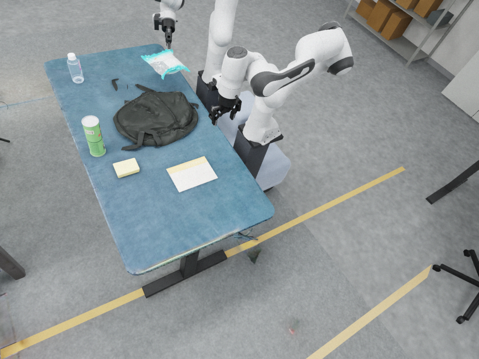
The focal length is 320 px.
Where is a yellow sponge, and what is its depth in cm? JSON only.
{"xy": [132, 165], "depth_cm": 147.8}
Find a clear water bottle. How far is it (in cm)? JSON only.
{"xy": [77, 75], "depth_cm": 170.7}
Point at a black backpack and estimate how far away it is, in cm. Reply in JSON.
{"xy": [156, 125], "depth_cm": 164.1}
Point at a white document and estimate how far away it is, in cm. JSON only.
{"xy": [191, 174], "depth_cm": 154.0}
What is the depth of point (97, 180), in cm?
142.8
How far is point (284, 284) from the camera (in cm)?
210.8
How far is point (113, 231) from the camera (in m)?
1.31
